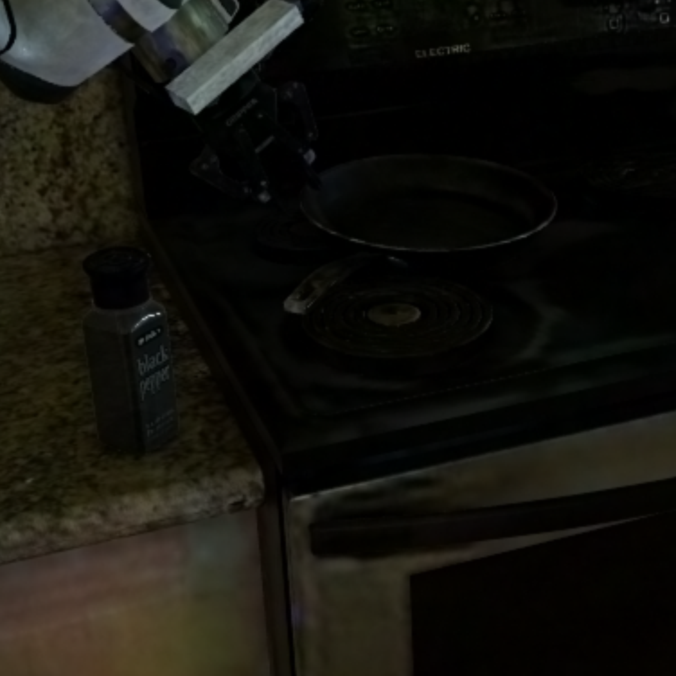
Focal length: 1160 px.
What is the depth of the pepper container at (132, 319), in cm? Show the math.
Actual span ≈ 17.8 cm
Edges: (115, 246), (140, 456)
Apparent span = sqrt((140 - 115)^2 + (456 - 246)^2) = 211 px
Distance = focal length * actual span / apparent span = 1160 * 17.8 / 211 = 97.9 cm
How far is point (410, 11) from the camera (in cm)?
140.5
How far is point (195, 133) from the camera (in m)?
1.39
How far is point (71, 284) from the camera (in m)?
1.35
